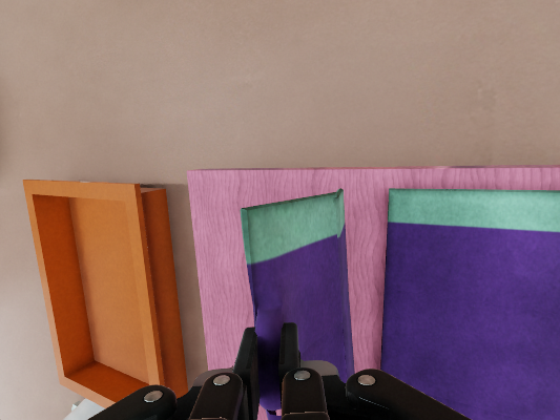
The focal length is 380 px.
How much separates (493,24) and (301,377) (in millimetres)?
305

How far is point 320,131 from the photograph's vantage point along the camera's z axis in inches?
15.20

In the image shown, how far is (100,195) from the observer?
0.516 m

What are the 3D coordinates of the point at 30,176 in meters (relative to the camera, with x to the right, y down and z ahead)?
(-0.457, -0.061, 0.728)

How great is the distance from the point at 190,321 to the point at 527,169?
1.537ft

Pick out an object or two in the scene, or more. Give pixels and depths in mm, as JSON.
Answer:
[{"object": "orange container", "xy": [95, 306], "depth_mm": 682}]

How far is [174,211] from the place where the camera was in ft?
1.738

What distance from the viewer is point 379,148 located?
356 millimetres

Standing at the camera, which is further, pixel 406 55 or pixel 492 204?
pixel 406 55

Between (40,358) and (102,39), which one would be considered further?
(40,358)

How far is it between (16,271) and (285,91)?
75.8 cm

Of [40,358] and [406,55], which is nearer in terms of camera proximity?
[406,55]

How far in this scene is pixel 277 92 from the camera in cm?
40.6

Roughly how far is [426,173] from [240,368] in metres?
0.193

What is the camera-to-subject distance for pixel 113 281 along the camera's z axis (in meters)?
0.636

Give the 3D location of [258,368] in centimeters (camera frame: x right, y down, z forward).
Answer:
(-0.8, 5.9, 14.4)

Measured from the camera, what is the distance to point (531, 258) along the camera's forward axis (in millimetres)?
231

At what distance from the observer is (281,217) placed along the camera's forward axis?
0.182m
